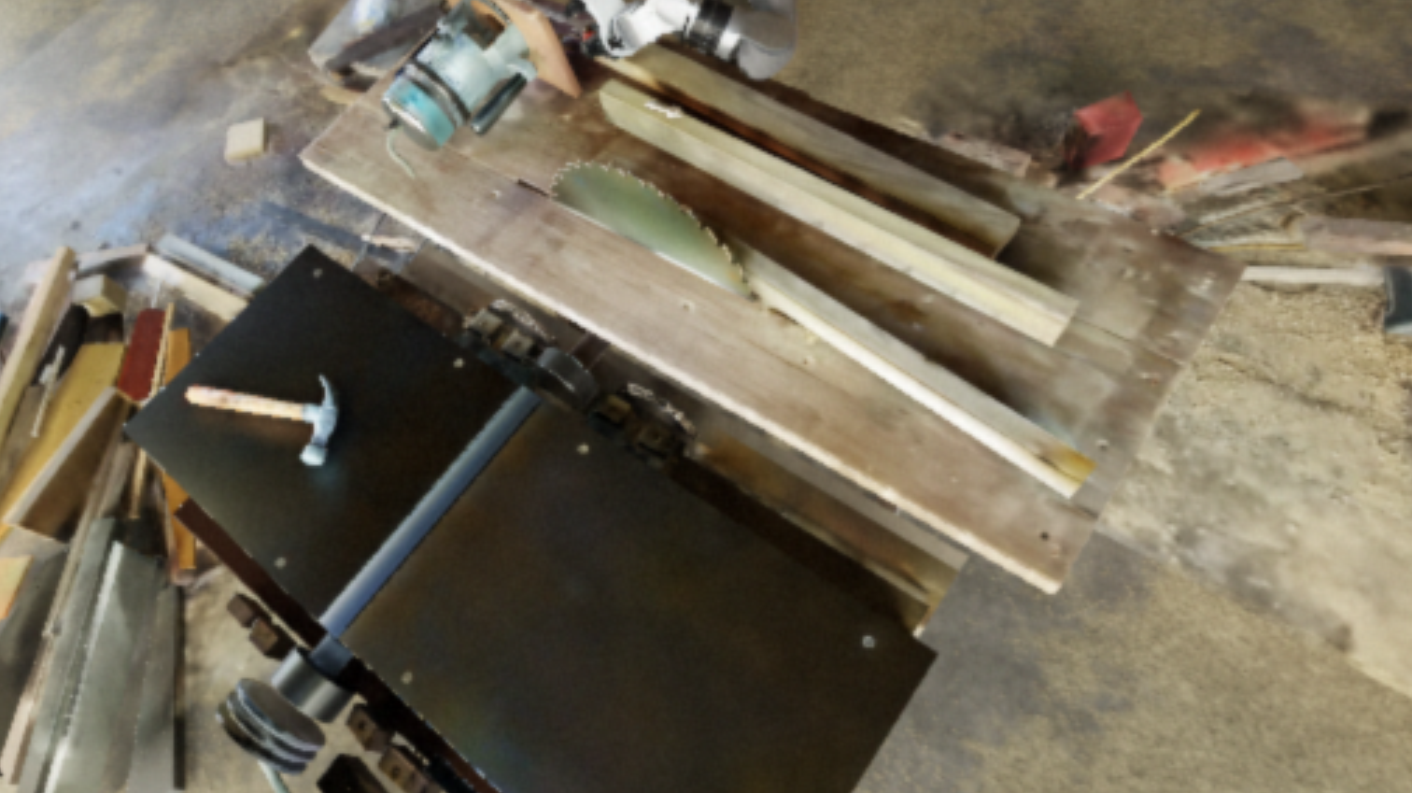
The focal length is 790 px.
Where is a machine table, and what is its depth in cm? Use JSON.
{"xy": [329, 525], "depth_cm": 105.6}
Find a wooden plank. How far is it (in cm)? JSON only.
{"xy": [900, 189], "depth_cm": 107.2}
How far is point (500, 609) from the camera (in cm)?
96.3
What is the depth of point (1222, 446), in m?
1.719
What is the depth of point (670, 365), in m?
1.051
